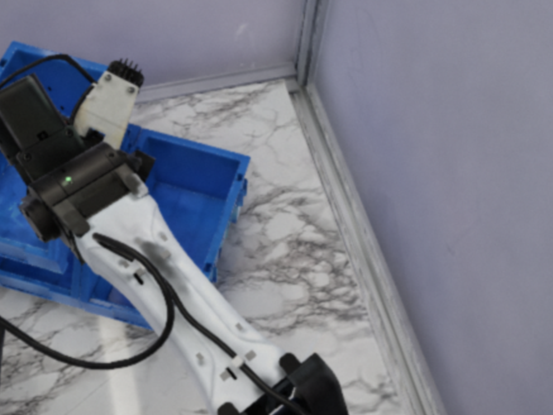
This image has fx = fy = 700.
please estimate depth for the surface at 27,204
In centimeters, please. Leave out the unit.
53.6
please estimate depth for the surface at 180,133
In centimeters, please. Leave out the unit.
108.7
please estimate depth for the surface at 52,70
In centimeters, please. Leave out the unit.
87.0
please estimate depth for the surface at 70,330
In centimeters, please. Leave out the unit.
92.0
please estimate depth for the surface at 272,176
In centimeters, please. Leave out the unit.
106.1
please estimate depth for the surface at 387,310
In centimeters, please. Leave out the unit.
101.0
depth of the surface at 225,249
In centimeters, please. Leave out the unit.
99.4
